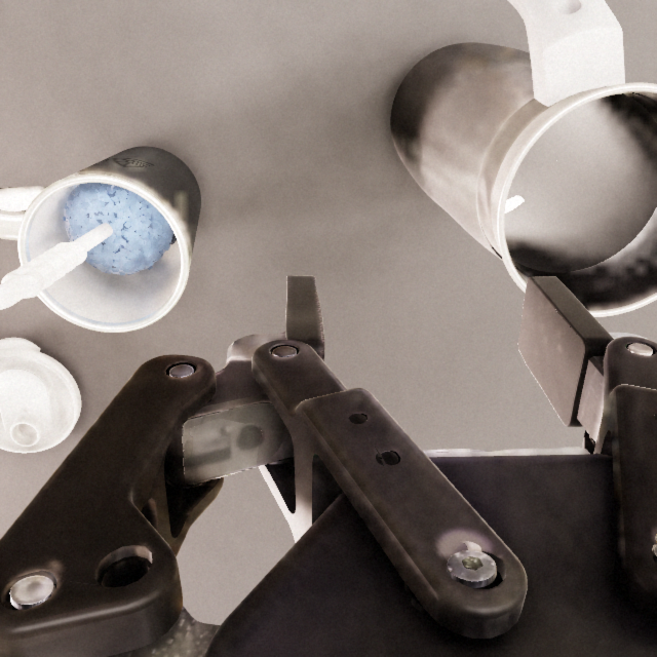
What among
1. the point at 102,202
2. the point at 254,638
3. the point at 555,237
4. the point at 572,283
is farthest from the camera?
the point at 102,202

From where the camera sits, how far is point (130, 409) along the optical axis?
103 millimetres

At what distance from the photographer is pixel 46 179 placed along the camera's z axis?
434 mm

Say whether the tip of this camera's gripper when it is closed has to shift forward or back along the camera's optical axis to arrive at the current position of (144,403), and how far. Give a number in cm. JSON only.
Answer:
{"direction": "back", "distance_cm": 6.7}

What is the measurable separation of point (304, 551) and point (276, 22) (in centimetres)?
38.7

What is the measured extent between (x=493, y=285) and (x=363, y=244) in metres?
0.104

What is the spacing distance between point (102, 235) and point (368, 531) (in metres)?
0.291

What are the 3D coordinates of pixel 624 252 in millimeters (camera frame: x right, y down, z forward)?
(122, -32, 268)

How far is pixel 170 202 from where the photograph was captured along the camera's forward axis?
0.334 meters

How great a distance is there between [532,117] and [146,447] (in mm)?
189

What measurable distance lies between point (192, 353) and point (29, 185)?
163mm

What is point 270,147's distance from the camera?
0.433 meters

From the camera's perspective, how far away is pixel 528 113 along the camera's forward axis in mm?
233

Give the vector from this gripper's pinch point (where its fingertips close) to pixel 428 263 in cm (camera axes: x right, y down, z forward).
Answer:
(5.0, -4.2, 30.4)

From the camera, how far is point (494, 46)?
1.135 feet

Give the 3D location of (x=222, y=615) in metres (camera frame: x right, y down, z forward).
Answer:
(-0.101, 0.274, 0.619)

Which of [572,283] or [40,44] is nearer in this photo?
[572,283]

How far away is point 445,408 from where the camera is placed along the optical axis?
0.531 m

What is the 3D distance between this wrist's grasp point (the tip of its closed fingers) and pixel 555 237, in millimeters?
175

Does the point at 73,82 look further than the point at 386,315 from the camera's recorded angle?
No

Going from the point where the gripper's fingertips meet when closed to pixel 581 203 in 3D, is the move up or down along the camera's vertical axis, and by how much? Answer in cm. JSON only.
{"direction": "up", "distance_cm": 5.6}

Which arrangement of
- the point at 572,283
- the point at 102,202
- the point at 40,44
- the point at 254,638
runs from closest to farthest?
the point at 254,638, the point at 572,283, the point at 102,202, the point at 40,44

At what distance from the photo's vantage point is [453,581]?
6.9cm

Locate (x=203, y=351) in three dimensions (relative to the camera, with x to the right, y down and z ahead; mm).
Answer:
(-95, 18, 496)

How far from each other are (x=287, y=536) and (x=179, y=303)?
0.241 metres

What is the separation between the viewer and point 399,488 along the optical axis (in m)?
0.082
